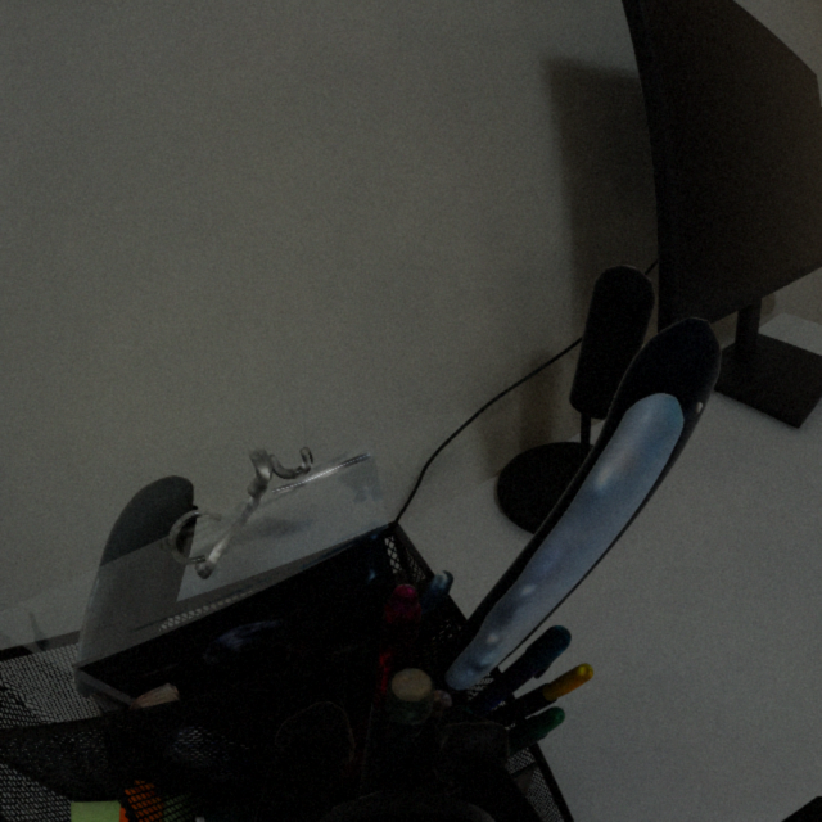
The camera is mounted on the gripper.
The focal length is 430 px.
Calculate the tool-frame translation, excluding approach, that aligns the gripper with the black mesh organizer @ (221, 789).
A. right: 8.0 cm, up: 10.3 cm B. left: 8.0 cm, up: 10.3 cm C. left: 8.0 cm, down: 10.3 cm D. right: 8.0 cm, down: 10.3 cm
C.
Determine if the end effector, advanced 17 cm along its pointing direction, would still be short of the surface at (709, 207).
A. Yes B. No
A.
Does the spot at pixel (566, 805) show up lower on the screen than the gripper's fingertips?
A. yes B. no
A.
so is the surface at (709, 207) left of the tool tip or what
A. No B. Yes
A.
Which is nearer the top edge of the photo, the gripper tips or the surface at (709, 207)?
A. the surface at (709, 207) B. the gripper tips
A.
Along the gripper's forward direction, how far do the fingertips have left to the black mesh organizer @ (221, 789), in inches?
0.3 in.
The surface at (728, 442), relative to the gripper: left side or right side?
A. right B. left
A.
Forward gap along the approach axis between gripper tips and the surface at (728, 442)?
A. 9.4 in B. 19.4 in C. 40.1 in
A.
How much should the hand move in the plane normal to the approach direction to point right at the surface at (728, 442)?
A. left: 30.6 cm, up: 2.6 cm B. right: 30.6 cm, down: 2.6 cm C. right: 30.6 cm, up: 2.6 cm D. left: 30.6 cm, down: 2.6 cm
B.
